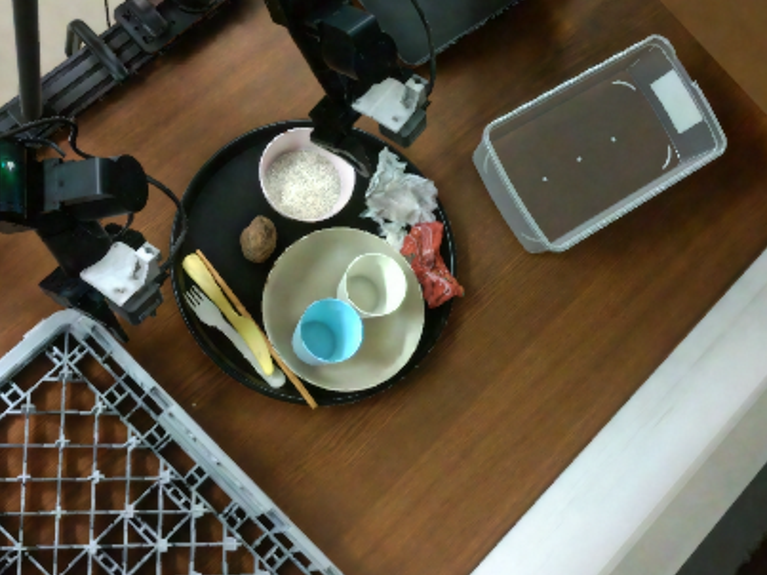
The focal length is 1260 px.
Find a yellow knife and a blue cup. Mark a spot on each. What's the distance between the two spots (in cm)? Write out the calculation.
Yellow knife: pixel (257, 343), depth ≈ 152.3 cm
Blue cup: pixel (326, 343), depth ≈ 156.1 cm
Difference across the image ≈ 7.8 cm
Depth difference = 156.1 - 152.3 = 3.8 cm
Straight-line distance = √(difference across the image² + depth difference²) = √(7.8² + 3.8²) = 8.7 cm
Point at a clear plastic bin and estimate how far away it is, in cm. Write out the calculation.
Location: (543, 187)
Edges: (496, 205), (698, 84)
Span in the image = √((698 - 496)² + (205 - 84)²) = 235 px
Physical span ≈ 33.2 cm
Depth = focal length · physical span / span in the image = 1260 · 33.2 / 235 = 178.0 cm
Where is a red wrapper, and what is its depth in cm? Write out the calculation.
Location: (423, 257)
Edges: (416, 222), (442, 302)
Span in the image = √((442 - 416)² + (302 - 222)²) = 84 px
Physical span ≈ 11.1 cm
Depth = focal length · physical span / span in the image = 1260 · 11.1 / 84 = 166.5 cm
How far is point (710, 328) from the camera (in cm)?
168.8
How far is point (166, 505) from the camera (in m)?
1.470
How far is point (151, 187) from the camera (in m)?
1.540
